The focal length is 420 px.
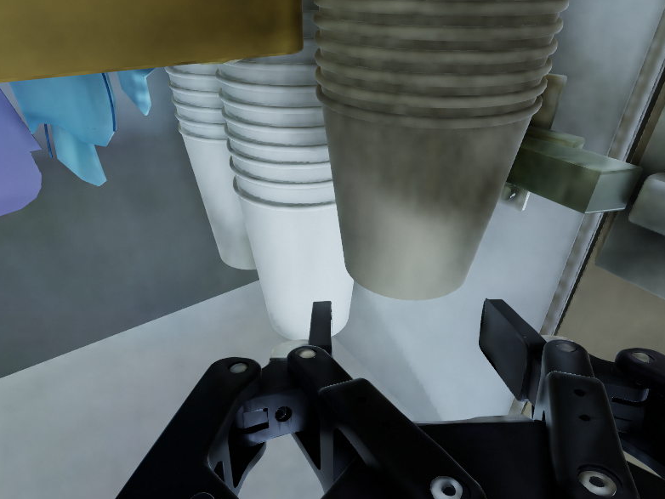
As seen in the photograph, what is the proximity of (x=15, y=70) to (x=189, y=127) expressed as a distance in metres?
0.187

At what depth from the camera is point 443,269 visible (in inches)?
5.71

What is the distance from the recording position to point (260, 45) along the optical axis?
121mm

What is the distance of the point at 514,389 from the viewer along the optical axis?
0.135 metres

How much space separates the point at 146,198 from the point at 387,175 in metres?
0.288

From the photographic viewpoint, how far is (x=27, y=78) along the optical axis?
0.314ft

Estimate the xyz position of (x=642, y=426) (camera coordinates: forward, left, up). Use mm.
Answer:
(117, -90, -51)

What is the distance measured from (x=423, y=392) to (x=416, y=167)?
0.214 metres

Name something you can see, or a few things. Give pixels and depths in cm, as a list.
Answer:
- brown cup [394,215]: 13.2 cm
- blue sachets [74,113]: 16.0 cm

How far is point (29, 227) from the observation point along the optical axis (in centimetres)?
31.7

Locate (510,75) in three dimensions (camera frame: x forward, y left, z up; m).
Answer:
(0.106, -0.044, 0.043)

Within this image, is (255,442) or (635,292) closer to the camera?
(255,442)

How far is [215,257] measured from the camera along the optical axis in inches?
16.52

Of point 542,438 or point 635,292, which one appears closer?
point 542,438

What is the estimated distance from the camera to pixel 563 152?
5.82 inches

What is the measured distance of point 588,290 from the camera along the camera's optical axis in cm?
16.0

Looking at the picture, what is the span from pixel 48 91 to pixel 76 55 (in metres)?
0.074

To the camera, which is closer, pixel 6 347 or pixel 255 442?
pixel 255 442
